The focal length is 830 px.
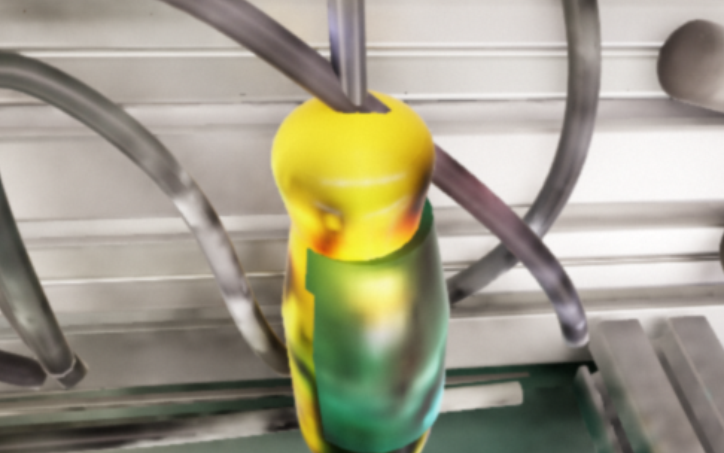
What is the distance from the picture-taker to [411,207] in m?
0.14

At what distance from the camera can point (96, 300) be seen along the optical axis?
0.623 feet

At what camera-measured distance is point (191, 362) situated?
21.1 cm

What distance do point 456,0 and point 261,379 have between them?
0.12 m

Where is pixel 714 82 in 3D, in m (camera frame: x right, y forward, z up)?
(0.064, 0.154, 0.026)

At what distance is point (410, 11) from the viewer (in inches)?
5.92

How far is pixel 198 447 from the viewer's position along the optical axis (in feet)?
0.76

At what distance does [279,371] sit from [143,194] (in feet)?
0.17

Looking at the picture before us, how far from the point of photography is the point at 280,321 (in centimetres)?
20.6

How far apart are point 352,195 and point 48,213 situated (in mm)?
72

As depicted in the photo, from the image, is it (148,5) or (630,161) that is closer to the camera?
(148,5)

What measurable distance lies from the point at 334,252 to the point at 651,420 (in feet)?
0.31

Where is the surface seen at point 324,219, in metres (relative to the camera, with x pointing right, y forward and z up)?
(-0.007, 0.140, 0.001)

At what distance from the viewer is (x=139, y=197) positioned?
17.1 cm

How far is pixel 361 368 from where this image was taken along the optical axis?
163mm
